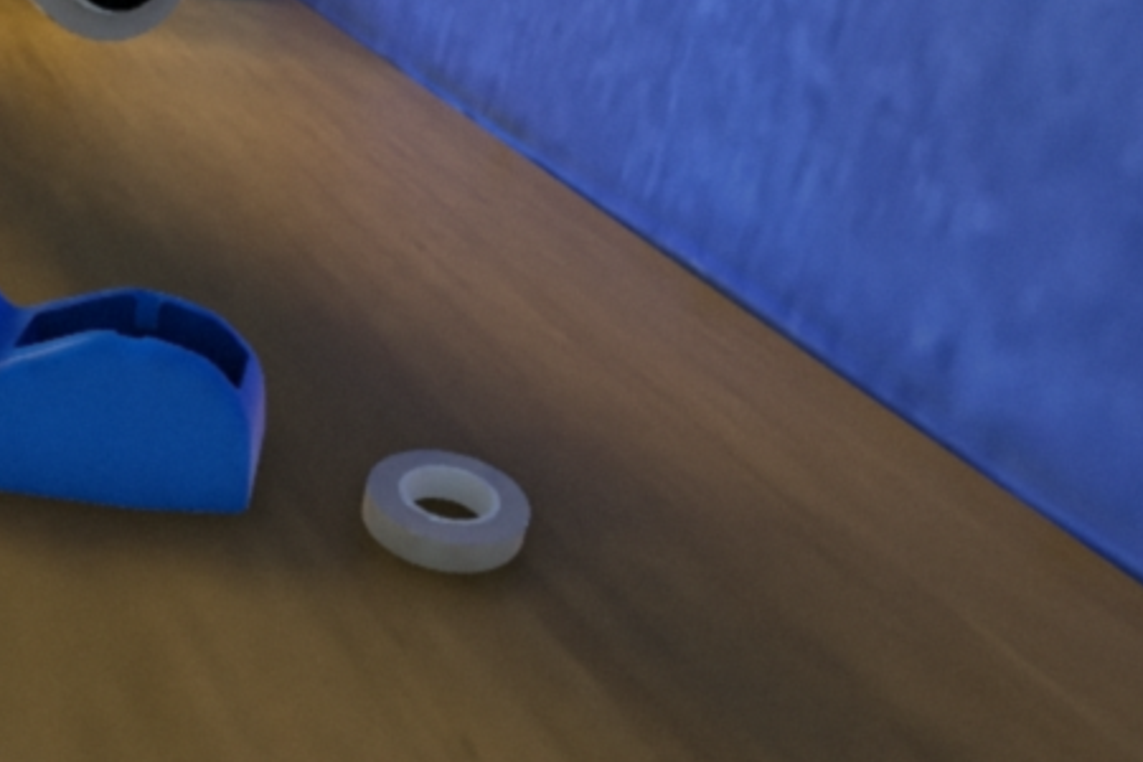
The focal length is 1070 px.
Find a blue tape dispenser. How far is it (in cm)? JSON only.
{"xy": [34, 425], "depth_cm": 27.6}
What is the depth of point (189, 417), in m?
0.284
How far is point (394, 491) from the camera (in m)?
0.308
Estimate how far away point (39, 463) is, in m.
0.279
